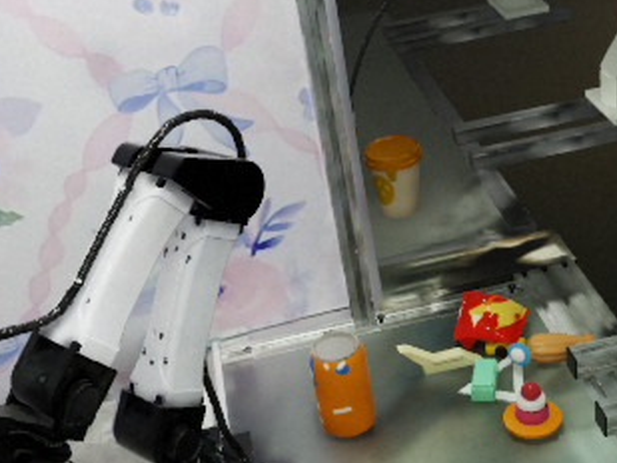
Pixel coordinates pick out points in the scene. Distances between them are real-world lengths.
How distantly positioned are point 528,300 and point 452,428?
0.887 feet

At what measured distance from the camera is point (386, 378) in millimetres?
1282

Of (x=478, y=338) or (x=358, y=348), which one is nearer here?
(x=358, y=348)

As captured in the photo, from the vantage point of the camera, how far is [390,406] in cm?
123.5

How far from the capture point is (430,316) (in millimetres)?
1384

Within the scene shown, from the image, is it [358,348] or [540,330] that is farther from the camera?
[540,330]

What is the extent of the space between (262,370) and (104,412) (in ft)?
0.683

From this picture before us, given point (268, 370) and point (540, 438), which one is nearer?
point (540, 438)

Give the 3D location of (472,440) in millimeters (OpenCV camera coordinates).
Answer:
(187, 238, 1159)

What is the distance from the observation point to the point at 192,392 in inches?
41.34

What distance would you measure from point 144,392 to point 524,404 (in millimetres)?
417

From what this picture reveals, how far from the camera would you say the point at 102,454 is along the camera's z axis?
4.104 feet

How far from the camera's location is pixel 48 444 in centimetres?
91.8

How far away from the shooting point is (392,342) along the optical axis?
1346 mm

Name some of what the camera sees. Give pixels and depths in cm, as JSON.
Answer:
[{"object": "round tiered toy", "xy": [534, 410], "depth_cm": 112.8}, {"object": "mint toy brick", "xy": [484, 382], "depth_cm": 120.2}, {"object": "orange can", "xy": [340, 414], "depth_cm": 117.1}, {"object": "cream angled bar", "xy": [444, 358], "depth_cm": 126.5}]

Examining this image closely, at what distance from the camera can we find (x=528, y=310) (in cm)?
131.5

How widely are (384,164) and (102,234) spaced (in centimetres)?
69.7

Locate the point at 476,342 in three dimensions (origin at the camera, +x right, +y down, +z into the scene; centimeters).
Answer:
(21.7, 14.3, 131.5)
